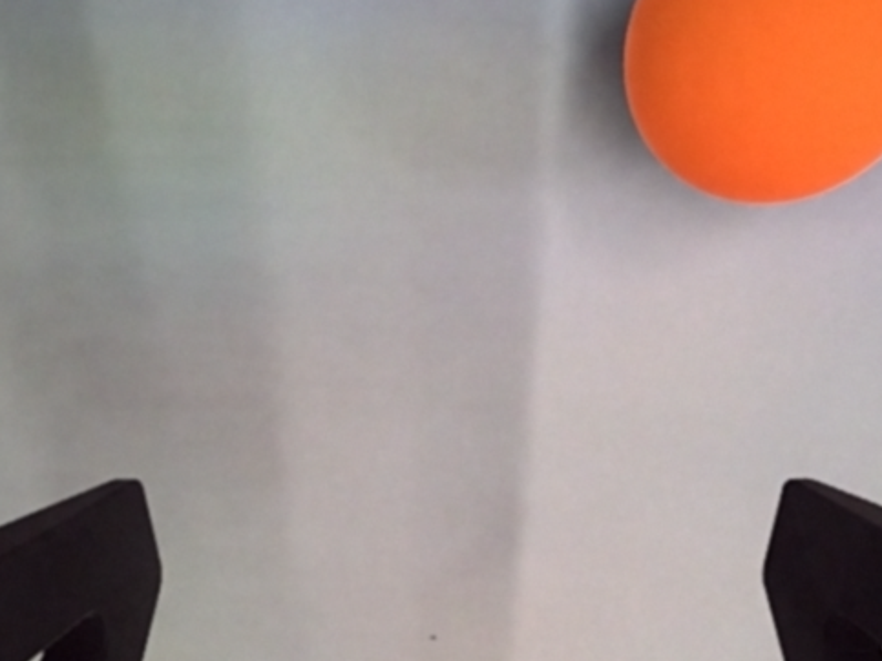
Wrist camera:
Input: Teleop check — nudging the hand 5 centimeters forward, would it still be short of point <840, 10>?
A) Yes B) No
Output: B
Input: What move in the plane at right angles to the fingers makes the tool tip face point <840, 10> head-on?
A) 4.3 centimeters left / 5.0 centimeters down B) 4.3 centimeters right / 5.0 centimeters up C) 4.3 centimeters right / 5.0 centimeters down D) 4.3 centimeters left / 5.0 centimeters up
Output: B
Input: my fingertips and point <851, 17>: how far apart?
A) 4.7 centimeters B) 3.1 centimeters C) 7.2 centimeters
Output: C
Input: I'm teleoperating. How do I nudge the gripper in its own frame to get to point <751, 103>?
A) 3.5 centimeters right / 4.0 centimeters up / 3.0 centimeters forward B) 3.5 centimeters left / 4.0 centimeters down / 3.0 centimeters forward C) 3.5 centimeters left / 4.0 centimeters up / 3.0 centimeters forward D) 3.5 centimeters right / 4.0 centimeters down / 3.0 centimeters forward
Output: A
